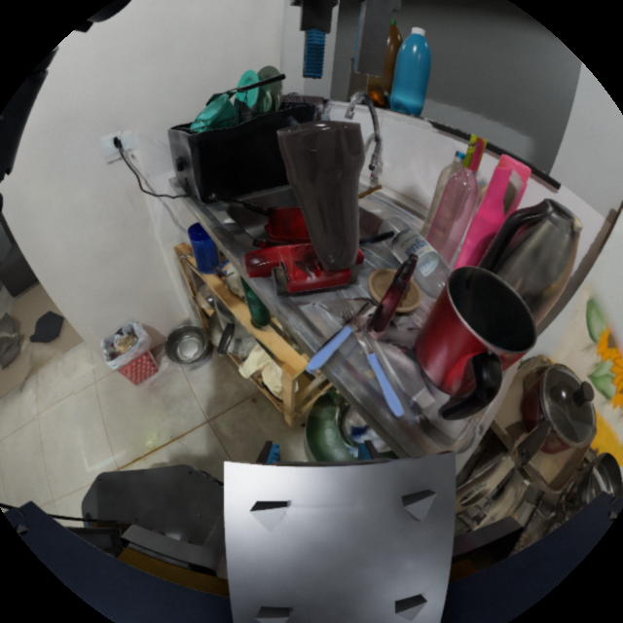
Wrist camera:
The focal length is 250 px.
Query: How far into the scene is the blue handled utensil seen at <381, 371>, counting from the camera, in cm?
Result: 33.4 centimeters.
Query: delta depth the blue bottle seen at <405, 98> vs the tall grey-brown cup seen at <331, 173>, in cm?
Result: 22.1 centimeters.
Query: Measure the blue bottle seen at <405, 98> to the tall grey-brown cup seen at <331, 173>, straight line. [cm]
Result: 53.5 centimeters.
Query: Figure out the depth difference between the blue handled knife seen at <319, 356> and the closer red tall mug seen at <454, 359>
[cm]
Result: 6.5 centimeters.
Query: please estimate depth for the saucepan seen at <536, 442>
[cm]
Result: 21.9 centimeters.
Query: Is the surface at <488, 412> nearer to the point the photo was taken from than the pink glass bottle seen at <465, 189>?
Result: Yep.
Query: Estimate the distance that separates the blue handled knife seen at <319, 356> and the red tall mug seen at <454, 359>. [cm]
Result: 17.6 centimeters.
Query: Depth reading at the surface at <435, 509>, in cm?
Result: 2.1 centimeters.
